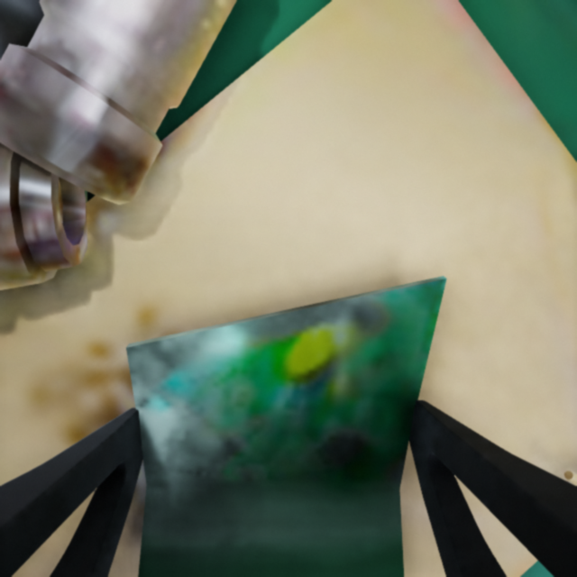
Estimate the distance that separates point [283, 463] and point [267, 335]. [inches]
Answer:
1.7 in
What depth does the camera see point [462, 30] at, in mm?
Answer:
111 mm
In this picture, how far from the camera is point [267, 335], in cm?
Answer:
9.9 cm
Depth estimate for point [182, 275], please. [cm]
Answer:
11.1 cm
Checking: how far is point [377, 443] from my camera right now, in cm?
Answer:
11.1 cm
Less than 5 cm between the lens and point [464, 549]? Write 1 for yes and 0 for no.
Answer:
0
